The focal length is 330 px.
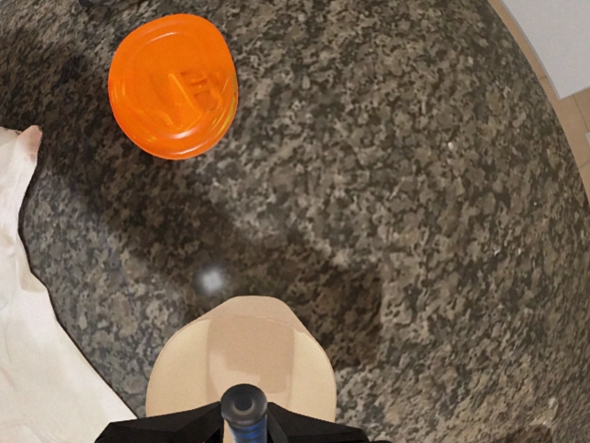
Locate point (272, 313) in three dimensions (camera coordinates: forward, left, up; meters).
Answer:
(0.148, 0.010, -0.042)

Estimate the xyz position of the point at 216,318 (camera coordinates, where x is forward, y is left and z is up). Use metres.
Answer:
(0.132, 0.033, -0.040)

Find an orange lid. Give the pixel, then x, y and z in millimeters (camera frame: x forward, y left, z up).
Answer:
(160,70), at (227, 101, 121)

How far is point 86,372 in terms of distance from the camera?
20.9 cm

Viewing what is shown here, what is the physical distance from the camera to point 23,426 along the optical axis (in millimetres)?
194

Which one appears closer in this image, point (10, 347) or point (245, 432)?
point (245, 432)

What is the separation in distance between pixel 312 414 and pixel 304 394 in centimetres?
2.4

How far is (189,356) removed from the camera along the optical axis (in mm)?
184

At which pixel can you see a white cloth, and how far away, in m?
(16, 356), 0.199 m

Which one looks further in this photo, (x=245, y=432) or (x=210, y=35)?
(x=210, y=35)

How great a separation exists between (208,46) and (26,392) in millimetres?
339

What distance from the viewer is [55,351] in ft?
0.678

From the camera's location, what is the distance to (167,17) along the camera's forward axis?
0.746 ft

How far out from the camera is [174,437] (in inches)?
2.32

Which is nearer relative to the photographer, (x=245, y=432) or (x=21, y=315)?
(x=245, y=432)

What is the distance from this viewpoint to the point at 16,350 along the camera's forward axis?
0.200 meters

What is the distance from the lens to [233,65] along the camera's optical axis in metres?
0.231

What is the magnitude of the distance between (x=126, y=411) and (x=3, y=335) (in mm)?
136

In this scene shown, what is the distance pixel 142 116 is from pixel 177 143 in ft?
0.119
